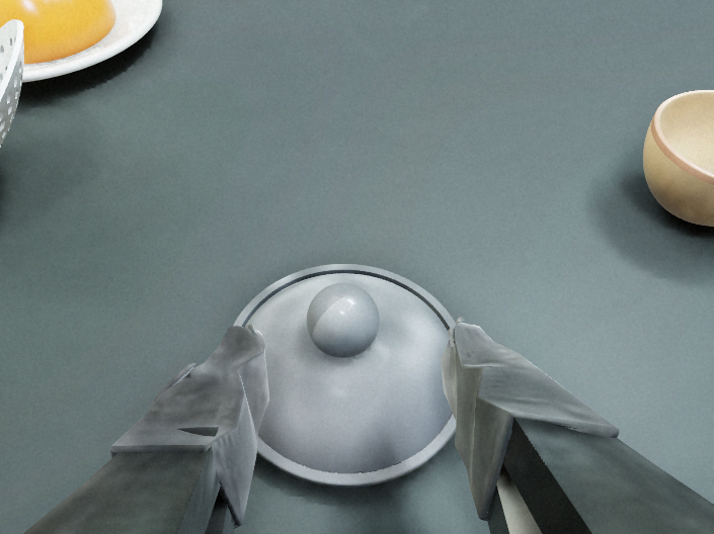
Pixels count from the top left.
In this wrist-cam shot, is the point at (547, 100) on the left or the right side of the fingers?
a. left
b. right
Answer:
b
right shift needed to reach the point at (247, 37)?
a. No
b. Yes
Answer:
a
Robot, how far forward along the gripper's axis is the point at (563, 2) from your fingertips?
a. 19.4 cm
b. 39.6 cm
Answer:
a
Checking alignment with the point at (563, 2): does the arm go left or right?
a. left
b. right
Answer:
b
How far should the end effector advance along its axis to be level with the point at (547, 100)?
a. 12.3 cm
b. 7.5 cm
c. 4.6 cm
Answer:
a
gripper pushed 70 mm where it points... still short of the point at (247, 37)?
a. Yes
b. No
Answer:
a
